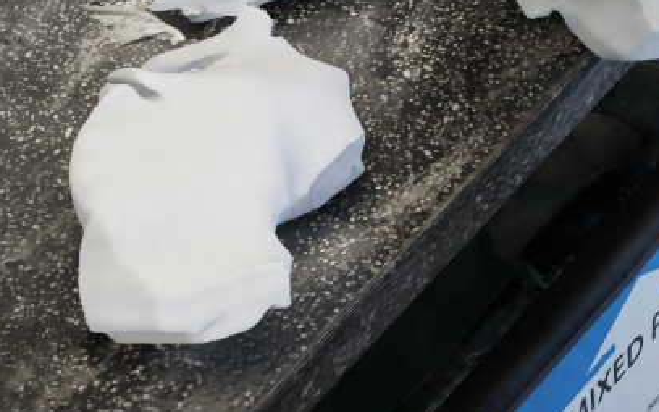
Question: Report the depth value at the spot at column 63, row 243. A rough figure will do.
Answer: 1.5 m from the camera.

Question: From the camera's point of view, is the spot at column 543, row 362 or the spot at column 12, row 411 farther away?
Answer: Probably the spot at column 543, row 362.

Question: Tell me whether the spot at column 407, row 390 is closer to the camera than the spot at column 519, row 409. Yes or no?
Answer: no

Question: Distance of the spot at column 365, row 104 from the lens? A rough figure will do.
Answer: The depth is 1.6 m.

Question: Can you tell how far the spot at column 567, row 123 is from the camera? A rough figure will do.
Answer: I'd say 1.6 m.

